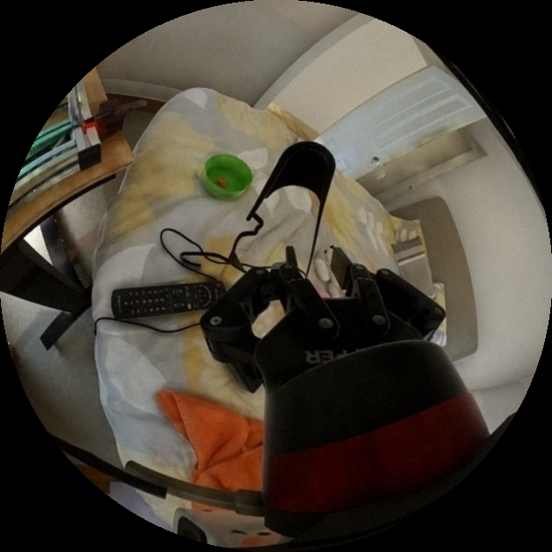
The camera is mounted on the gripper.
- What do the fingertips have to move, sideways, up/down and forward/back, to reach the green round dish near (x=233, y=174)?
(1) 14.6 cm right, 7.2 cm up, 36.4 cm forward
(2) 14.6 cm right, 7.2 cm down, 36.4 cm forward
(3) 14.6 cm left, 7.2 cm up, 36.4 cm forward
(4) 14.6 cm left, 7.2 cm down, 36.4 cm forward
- (3) 14.6 cm left, 7.2 cm up, 36.4 cm forward
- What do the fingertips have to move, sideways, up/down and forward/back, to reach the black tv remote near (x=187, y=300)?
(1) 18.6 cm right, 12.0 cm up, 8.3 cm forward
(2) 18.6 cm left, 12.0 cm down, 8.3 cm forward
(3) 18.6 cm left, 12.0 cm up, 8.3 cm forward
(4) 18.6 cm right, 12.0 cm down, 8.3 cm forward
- (2) 18.6 cm left, 12.0 cm down, 8.3 cm forward
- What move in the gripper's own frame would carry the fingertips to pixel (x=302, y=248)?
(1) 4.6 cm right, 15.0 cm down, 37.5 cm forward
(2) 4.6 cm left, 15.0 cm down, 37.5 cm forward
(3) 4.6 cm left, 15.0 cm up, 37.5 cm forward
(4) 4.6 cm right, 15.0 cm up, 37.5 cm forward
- (1) 4.6 cm right, 15.0 cm down, 37.5 cm forward
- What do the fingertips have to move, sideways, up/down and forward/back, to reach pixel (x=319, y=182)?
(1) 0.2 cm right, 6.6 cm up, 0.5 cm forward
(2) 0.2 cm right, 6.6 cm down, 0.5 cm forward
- (1) 0.2 cm right, 6.6 cm up, 0.5 cm forward
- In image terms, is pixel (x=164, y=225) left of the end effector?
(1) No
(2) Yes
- (2) Yes
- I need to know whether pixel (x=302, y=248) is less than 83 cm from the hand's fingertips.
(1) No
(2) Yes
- (2) Yes
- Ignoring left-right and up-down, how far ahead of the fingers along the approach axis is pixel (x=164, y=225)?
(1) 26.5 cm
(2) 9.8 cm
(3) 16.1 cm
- (3) 16.1 cm
